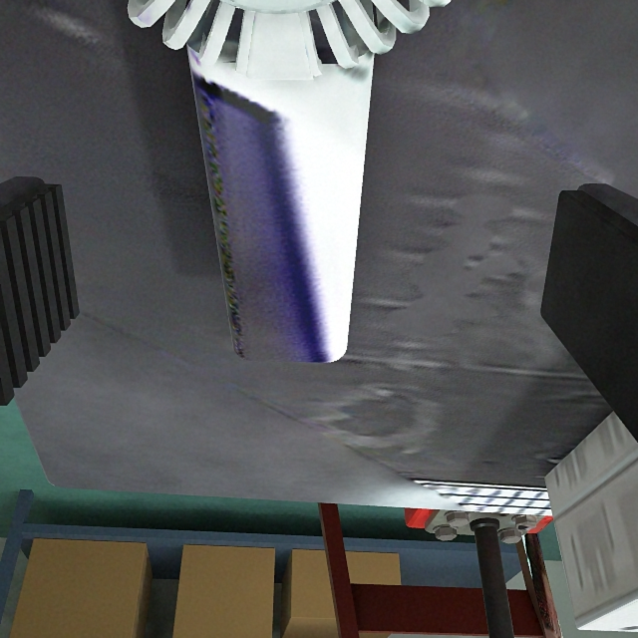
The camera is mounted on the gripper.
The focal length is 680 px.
What's the range from the camera to the spot at pixel (359, 424) (centimeters)? Leave out the unit. -> 25.3
From this vantage point, how far off is the spot at pixel (250, 479) (centimeters)? Leave out the unit. -> 29.3
For this image, determine the depth of the dark red chair near (366, 601). [centimeters] Leave out the unit. -> 107.5
How far off is the handheld fan near (254, 107) from whoever took this picture (centimeters)? Leave out the unit. -> 10.6
Give the 3D distance separating the spot at pixel (161, 362) and the dark red chair near (366, 601). [centimeters] Leave out the unit. -> 96.9
How far into the scene is the spot at pixel (360, 589), counting from the camera (centimeters)? Leave out the unit. -> 108.5
Along the viewing direction, how far away is the spot at pixel (517, 629) (centimeters)? Leave out the unit. -> 108.2
How much deeper does the spot at pixel (450, 619) sit in the image than the spot at pixel (82, 67) (centimeters)? Leave out the unit. -> 94.3
